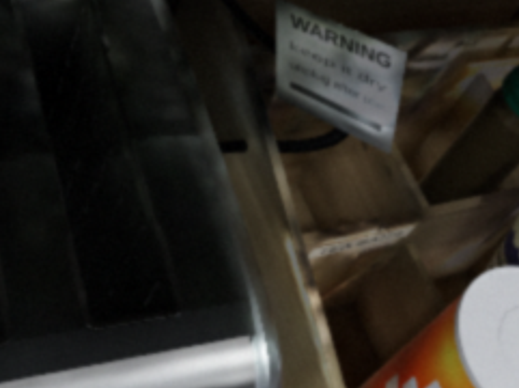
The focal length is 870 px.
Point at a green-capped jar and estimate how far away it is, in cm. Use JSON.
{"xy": [500, 141], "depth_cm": 48.2}
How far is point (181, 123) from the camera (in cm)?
34.7
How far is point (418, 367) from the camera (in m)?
0.384
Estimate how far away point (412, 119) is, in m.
0.597
